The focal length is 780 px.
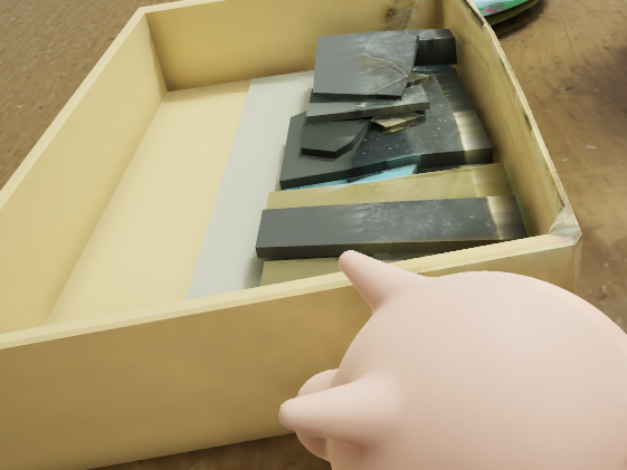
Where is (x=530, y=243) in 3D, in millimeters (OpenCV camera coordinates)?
(45, 2, 160)

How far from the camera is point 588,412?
0.095 metres

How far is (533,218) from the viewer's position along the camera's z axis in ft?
0.695

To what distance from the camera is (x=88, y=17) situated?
49.7cm

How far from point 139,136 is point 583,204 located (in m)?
0.179

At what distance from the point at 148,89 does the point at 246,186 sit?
0.093 metres

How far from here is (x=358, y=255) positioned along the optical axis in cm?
12.3

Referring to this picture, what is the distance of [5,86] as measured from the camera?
416 mm

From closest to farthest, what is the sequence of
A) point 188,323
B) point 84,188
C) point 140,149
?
point 188,323 < point 84,188 < point 140,149

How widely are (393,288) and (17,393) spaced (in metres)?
0.096

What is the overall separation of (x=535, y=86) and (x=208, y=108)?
0.455 ft

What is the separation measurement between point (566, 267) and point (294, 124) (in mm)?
147

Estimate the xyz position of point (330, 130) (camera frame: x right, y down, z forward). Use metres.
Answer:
(0.006, -0.037, 0.272)

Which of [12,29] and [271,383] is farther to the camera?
[12,29]

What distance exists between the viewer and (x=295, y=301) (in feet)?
0.530

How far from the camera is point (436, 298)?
0.352 ft

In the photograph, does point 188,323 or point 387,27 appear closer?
point 188,323

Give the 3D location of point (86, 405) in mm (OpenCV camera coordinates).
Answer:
(-50, 38, 173)

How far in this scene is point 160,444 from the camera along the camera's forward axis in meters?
0.182

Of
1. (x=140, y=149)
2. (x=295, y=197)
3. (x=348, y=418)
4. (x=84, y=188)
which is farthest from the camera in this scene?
(x=140, y=149)

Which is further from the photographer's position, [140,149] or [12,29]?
[12,29]

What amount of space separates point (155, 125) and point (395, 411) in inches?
10.19

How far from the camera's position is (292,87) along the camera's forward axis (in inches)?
13.36
